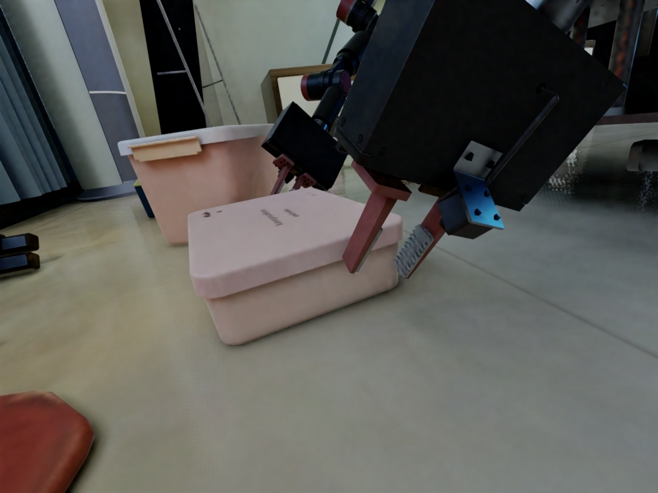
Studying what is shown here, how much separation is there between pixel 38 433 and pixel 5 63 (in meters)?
1.43

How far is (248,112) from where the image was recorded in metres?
1.77

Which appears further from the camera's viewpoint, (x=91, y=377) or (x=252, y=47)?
(x=252, y=47)

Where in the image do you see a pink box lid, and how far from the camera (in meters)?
[269, 234], 0.294 meters

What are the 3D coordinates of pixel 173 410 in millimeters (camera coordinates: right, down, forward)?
(-103, 109, 203)

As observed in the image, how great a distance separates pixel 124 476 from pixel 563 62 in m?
0.31

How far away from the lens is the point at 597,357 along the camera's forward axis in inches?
7.79

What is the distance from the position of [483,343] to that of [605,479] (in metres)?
0.09

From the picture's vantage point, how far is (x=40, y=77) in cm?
113.7

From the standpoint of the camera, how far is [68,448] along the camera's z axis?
17.1 centimetres

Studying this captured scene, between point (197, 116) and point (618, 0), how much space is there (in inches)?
63.63

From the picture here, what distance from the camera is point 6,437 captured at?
18.3cm

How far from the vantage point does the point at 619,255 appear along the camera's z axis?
312mm

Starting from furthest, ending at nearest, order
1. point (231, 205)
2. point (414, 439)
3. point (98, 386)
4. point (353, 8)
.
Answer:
point (353, 8) > point (231, 205) > point (98, 386) > point (414, 439)

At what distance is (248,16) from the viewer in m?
1.63

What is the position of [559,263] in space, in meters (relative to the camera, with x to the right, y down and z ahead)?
(0.235, 0.018, 0.313)

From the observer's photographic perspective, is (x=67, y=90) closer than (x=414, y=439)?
No

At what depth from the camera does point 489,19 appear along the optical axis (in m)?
0.13
